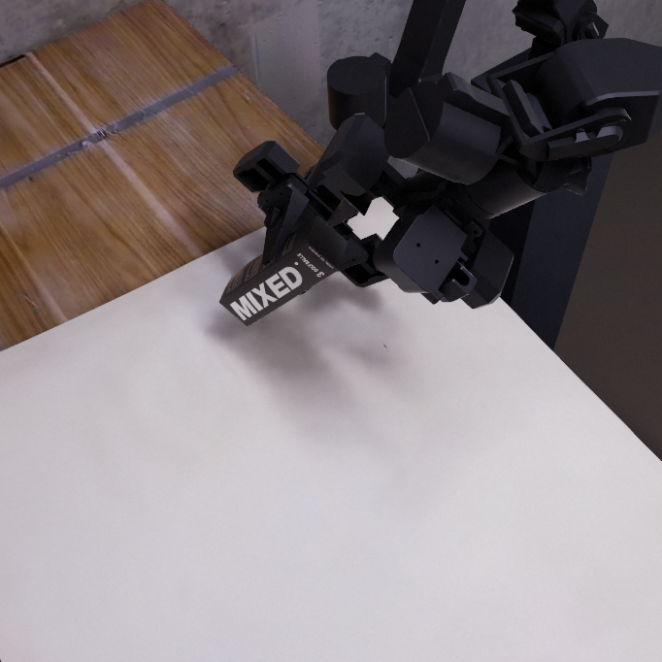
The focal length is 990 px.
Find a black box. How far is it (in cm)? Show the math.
Pixel: (256, 282)
Opposite edges: (273, 257), (299, 295)
Size in the image = sqrt((299 - 273)**2 + (295 - 257)**2) = 46 px
Real size ~ 4.5 cm
Distance = focal length * real size / size in the image = 990 * 4.5 / 46 = 96.8 cm
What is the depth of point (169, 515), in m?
0.93
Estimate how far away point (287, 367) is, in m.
1.02
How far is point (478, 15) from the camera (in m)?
1.89
